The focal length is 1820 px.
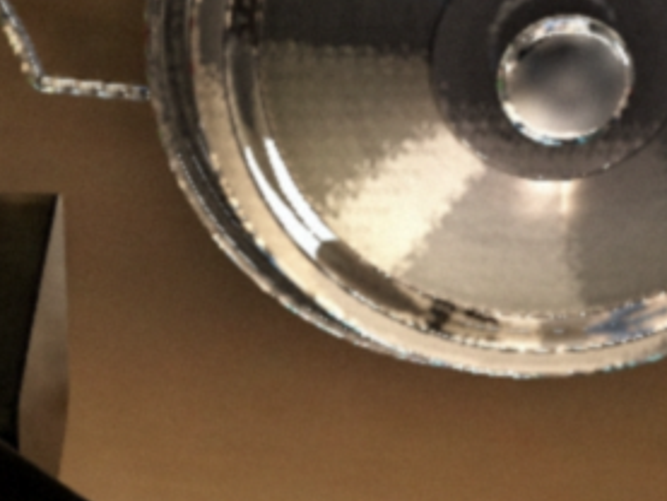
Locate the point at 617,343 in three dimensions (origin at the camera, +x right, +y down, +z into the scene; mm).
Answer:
(41, 13, 264)

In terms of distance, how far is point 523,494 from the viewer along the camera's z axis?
0.314 m

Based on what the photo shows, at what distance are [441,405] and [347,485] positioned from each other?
0.022 m

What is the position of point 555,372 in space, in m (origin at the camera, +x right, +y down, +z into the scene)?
(0.032, 0.018, 0.266)

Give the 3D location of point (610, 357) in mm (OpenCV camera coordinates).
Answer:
(40, 16, 265)

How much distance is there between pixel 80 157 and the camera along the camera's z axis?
0.283 m

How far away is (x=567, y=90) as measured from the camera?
0.235 metres

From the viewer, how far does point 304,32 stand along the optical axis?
245 mm

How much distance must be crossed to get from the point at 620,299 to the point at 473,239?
0.078ft

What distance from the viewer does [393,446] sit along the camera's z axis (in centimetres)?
30.9

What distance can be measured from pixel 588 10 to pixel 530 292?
0.044m

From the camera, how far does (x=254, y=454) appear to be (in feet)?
1.013

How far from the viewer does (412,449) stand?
1.015 ft

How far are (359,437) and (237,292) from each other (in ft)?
0.113

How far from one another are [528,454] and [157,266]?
72mm

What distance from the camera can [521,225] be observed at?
0.256 metres

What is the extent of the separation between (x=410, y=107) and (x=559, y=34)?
25 millimetres

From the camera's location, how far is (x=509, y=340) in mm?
265
